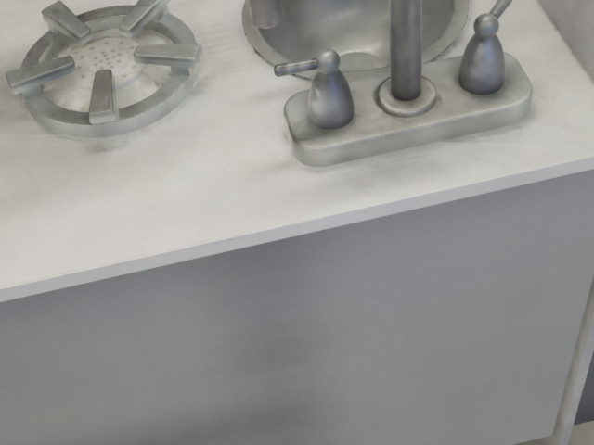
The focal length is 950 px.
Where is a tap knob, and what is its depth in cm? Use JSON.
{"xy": [488, 52], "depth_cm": 58.7}
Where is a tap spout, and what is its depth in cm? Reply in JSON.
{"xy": [406, 75], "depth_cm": 58.8}
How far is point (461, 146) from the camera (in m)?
0.602
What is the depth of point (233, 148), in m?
0.627
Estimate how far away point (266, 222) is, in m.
0.582
